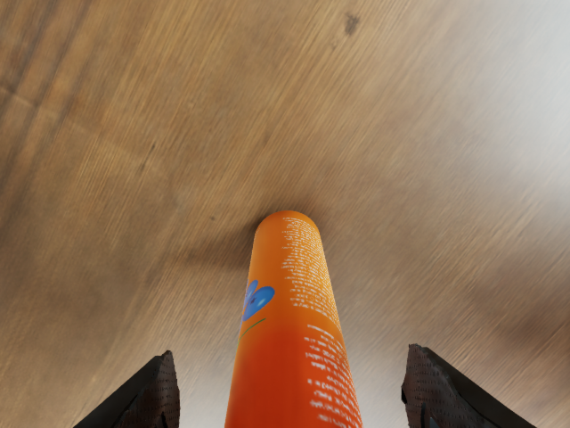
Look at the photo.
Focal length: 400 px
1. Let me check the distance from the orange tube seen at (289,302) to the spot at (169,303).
9.7 centimetres
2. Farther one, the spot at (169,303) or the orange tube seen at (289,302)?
the spot at (169,303)
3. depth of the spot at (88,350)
18.7 centimetres
